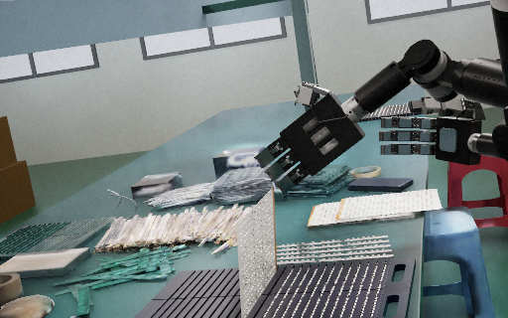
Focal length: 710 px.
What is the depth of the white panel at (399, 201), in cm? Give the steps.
Real span ≈ 22.8 cm
Opposite edges: (338, 208), (438, 198)
Span in pixels = √((438 - 338)² + (208 - 198)²) = 100 px
Distance from the camera = focal length · real span / span in pixels = 710 · 22.8 / 100 = 161.9 cm
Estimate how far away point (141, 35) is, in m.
1.64
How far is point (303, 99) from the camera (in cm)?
127.5
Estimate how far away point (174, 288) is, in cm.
132.0
